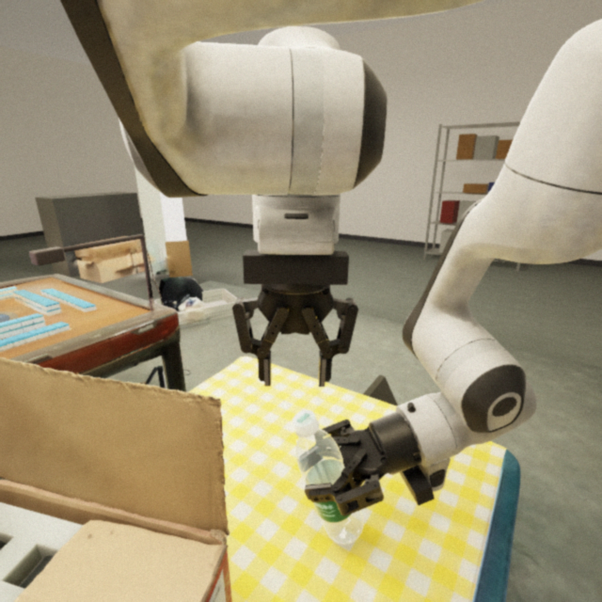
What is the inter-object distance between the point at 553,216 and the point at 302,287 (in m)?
0.221

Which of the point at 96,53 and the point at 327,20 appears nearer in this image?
the point at 327,20

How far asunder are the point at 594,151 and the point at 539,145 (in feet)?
0.123

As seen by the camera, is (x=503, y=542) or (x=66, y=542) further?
(x=503, y=542)

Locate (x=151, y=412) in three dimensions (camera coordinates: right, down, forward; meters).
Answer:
(-0.146, 0.109, 0.360)

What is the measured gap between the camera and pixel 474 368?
43.5 centimetres

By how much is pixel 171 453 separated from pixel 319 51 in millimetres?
367

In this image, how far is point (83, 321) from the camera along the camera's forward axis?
4.407ft

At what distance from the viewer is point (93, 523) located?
39.1cm

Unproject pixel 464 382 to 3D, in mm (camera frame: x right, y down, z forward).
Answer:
(194, 97, 437)

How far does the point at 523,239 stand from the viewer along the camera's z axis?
326 mm

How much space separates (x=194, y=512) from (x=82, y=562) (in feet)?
0.353

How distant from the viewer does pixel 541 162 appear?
0.960 feet

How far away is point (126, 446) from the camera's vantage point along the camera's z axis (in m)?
0.380

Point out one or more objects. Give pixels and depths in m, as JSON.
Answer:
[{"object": "clear plastic bottle", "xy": [320, 453], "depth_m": 0.477}]

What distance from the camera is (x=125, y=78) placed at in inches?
5.59

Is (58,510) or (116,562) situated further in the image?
(58,510)

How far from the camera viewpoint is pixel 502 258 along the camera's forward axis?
1.229ft
